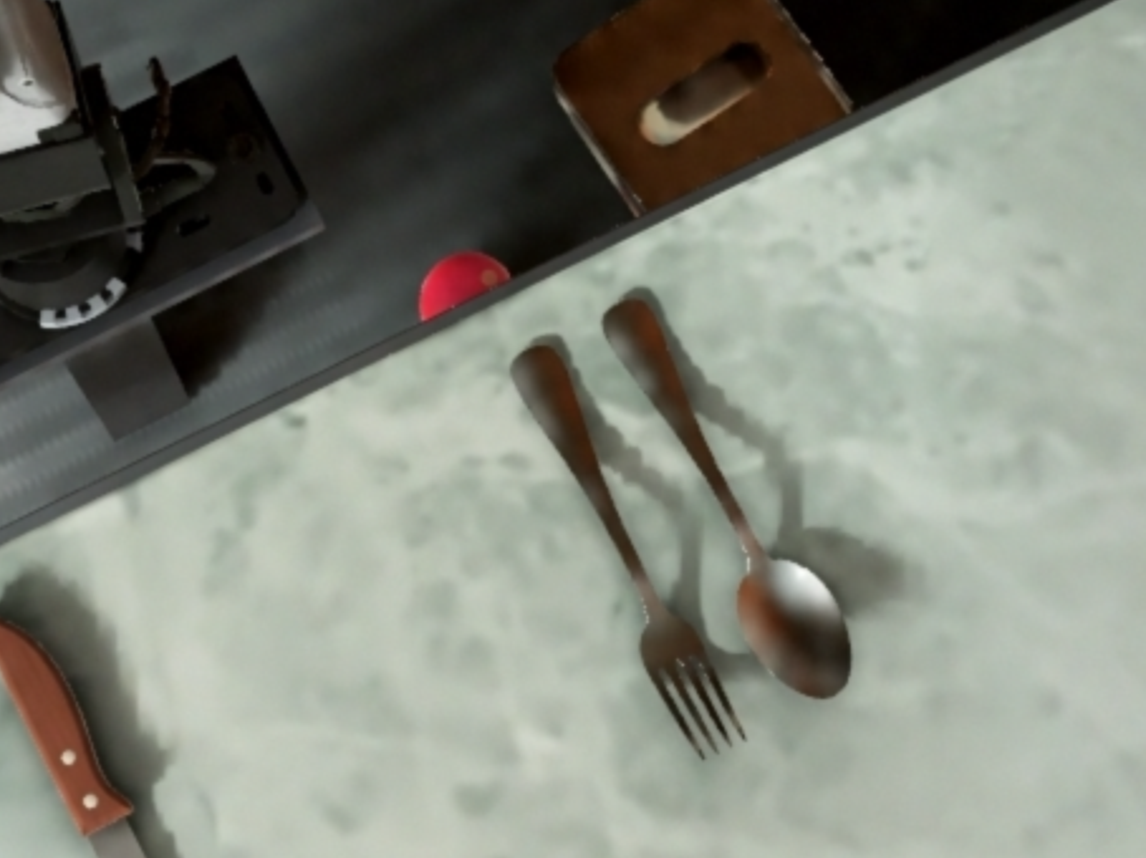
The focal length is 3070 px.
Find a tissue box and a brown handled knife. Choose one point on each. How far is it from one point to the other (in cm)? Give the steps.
Tissue box: pixel (667, 109), depth ≈ 156.3 cm
Brown handled knife: pixel (59, 753), depth ≈ 124.8 cm
Difference in the image plane ≈ 39.2 cm
Depth difference = 156.3 − 124.8 = 31.5 cm
Straight-line distance = √(difference in the image plane² + depth difference²) = √(39.2² + 31.5²) = 50.3 cm
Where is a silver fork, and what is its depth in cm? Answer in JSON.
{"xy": [564, 422], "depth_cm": 128.3}
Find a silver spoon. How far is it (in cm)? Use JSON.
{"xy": [803, 624], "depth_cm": 126.5}
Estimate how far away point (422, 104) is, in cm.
164.5
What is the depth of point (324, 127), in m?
1.643
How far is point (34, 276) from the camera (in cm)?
122.9
